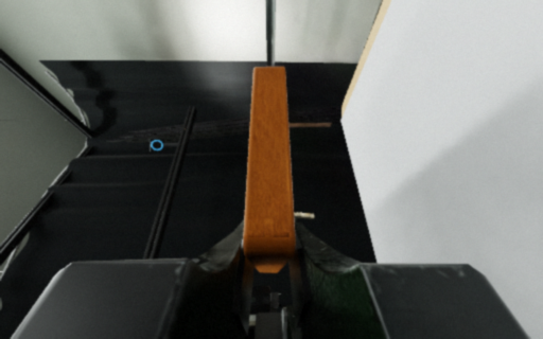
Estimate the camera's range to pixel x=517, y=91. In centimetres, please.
It's roughly 12.7 centimetres from the lens.
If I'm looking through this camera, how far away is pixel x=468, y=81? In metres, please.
Roughly 0.158 metres.
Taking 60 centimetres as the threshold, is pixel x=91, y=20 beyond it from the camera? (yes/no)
yes
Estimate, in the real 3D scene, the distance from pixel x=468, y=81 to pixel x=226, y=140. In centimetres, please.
They're about 145.9 centimetres apart.
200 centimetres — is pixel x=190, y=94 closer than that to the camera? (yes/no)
yes
